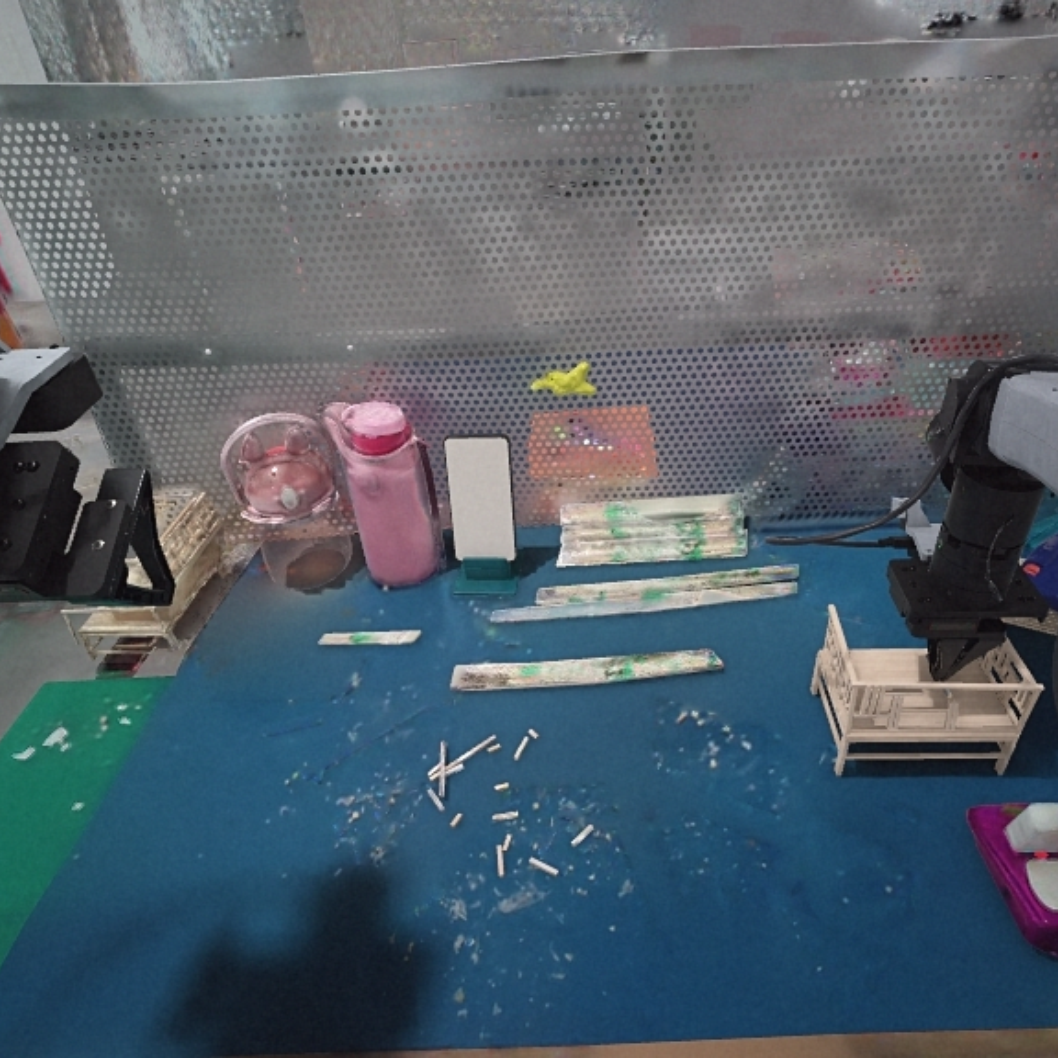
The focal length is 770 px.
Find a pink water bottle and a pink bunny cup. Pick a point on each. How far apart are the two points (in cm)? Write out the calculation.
Pink water bottle: at (390, 531), depth ≈ 85.1 cm
Pink bunny cup: at (300, 526), depth ≈ 84.2 cm
Gap across the image ≈ 9.6 cm
Depth gap = 85.1 − 84.2 = 0.9 cm
Distance = √(gap across the image² + depth gap²) = √(9.6² + 0.9²) = 9.6 cm
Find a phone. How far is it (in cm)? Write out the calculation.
Pixel: (487, 513)
Opposite edges: (476, 433), (484, 556)
Span in the image = √((484 − 476)² + (556 − 433)²) = 123 px
Physical span ≈ 14.2 cm
Depth = focal length × physical span / span in the image = 770 × 14.2 / 123 = 88.9 cm
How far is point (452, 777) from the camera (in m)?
0.67
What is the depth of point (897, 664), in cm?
68.9
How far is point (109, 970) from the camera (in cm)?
55.0
